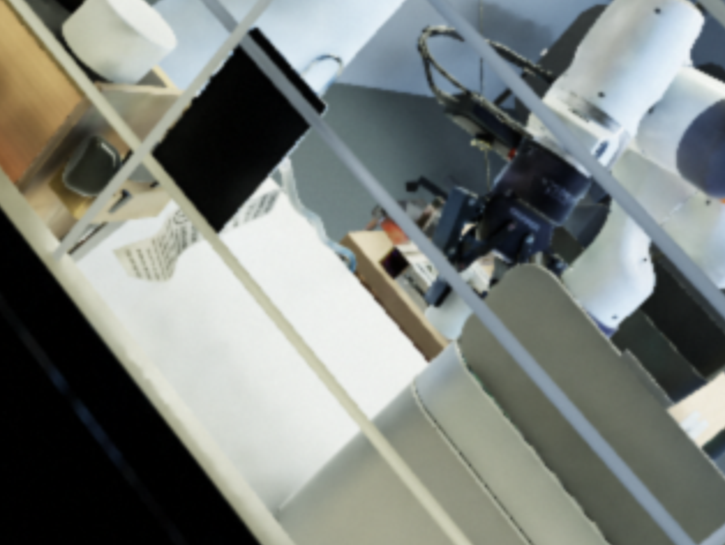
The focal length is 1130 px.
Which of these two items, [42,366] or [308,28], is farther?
[308,28]

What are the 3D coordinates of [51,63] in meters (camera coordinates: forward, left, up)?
(0.789, 0.213, 0.144)

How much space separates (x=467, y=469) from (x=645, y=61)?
0.398 meters

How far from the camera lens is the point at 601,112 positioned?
3.194 ft

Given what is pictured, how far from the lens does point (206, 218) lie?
717 mm

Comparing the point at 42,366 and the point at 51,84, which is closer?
the point at 42,366

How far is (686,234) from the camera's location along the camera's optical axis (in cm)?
151.3

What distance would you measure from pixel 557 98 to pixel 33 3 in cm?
44.5

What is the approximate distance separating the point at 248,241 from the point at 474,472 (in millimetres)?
494

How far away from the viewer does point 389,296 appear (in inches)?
66.09

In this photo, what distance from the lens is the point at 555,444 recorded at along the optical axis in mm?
785

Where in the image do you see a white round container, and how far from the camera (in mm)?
(116, 54), 787 mm

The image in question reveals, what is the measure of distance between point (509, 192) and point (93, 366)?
0.418 metres

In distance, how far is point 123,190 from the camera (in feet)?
2.723

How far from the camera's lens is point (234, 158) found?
70.4 cm

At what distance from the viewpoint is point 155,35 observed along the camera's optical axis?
79.9 centimetres

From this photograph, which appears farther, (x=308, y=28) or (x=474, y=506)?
(x=308, y=28)

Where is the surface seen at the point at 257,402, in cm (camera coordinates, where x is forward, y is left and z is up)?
(101.8, 9.3, -11.6)
